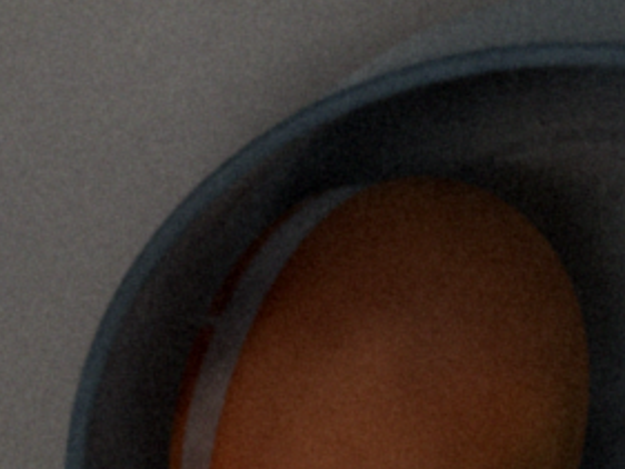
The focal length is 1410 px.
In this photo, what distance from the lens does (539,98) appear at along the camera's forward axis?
186 mm

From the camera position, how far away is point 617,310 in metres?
0.191

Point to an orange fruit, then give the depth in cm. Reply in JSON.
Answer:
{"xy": [310, 432], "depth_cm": 14.5}

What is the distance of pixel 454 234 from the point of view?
156mm

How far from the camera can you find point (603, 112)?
7.26 inches

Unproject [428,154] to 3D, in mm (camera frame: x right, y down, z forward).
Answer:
(16, -11, 192)

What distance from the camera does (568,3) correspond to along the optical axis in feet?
0.535

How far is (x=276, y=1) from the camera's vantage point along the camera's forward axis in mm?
195

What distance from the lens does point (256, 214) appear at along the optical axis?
7.40 inches

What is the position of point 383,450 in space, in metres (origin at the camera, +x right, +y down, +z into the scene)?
(0.007, 0.022, 0.146)

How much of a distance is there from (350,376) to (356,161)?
0.181ft

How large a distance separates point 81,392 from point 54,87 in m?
0.066

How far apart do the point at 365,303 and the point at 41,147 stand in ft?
0.261

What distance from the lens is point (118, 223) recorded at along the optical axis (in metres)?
0.211

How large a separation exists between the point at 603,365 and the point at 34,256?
3.40 inches
